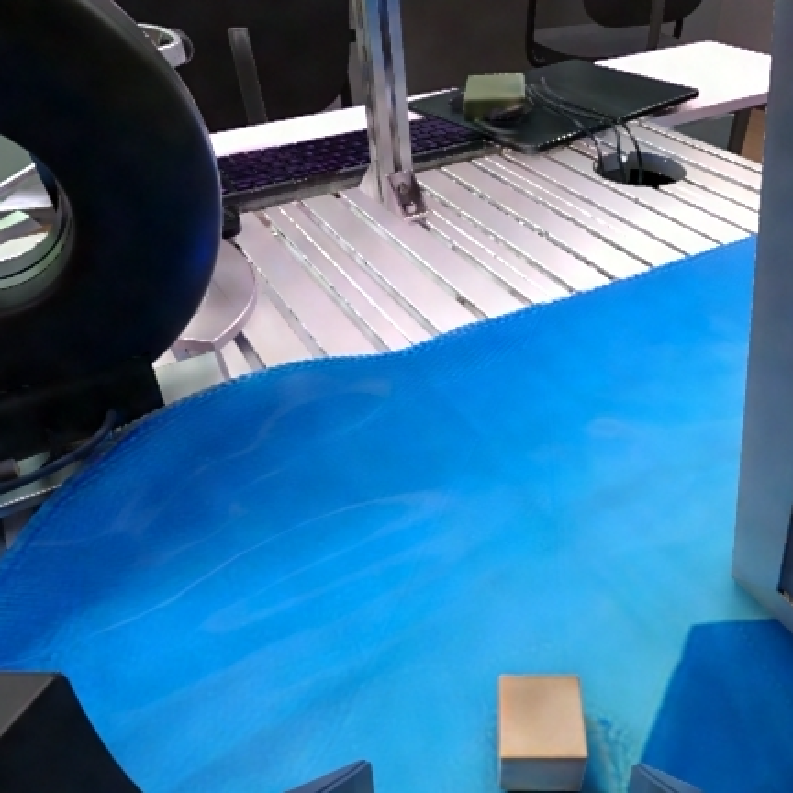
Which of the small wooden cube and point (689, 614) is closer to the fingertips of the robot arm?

The small wooden cube.

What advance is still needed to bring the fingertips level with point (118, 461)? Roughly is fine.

0.21 metres.

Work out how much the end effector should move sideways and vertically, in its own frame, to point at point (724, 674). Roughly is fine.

Right 0.09 metres, then down 0.08 metres.

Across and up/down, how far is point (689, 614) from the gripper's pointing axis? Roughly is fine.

Right 0.09 metres, then down 0.07 metres.

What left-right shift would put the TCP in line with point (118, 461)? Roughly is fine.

Left 0.21 metres.

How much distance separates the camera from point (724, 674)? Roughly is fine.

0.28 metres.

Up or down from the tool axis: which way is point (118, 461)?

Down.

